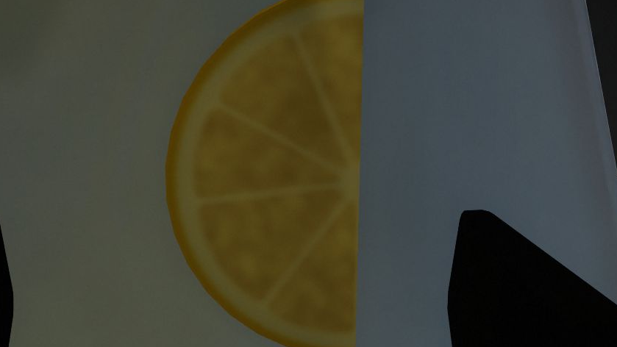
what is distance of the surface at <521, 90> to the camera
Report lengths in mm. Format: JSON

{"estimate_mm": 135}

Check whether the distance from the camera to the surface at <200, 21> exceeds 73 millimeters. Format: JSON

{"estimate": true}

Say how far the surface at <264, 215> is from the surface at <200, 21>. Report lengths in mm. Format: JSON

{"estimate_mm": 28}

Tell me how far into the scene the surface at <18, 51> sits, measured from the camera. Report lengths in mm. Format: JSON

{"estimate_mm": 130}

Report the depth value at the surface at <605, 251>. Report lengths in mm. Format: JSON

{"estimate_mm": 143}

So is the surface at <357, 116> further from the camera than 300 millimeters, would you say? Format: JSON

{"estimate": false}

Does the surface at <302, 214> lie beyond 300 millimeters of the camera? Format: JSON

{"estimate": false}

